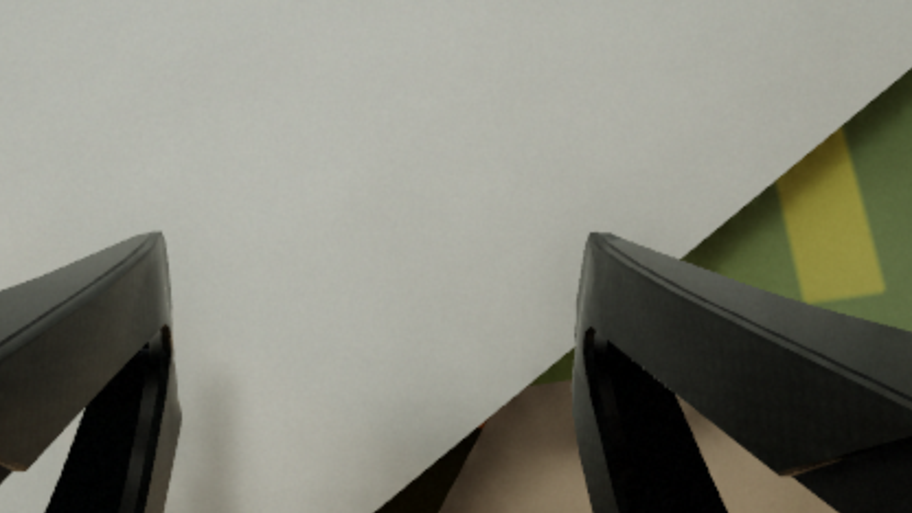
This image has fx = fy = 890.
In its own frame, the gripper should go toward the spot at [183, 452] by 1 in to the left and 2 in down.
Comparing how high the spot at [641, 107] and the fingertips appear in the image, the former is higher.
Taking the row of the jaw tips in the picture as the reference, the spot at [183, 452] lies below it.
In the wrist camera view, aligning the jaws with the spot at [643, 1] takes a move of 2 in to the right and 1 in up.
